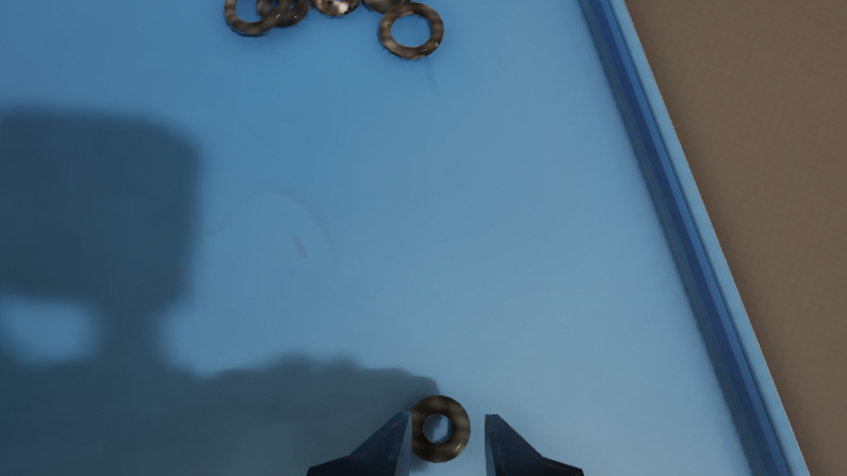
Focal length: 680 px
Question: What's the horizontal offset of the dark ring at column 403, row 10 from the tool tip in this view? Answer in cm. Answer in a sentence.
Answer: Seen from the wrist camera, the dark ring at column 403, row 10 is offset from the fingertips by 1.2 centimeters to the left.

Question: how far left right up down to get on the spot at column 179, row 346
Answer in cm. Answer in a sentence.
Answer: For the TCP to aim directly at the spot at column 179, row 346, the required in-plane correction is 6.2 centimeters to the left and 0.7 centimeters up.

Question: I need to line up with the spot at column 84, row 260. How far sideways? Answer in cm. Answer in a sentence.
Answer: The horizontal offset in the image from the tool tip to the spot at column 84, row 260 is 8.8 centimeters to the left.

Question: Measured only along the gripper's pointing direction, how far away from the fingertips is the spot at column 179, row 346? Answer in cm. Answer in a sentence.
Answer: Along the gripper's pointing direction, the spot at column 179, row 346 lies ahead of the fingertips by 2.6 centimeters.

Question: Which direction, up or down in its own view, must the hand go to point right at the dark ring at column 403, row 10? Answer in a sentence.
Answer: To be aimed dead at the dark ring at column 403, row 10, I should move in my camera view up.

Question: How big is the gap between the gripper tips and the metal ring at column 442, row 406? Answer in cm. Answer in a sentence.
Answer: The metal ring at column 442, row 406 lies roughly 1.7 centimeters from the fingertips.

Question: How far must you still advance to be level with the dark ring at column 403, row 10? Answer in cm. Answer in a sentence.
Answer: The forward distance from the fingertips along the approach axis to the dark ring at column 403, row 10 is 7.0 centimeters.

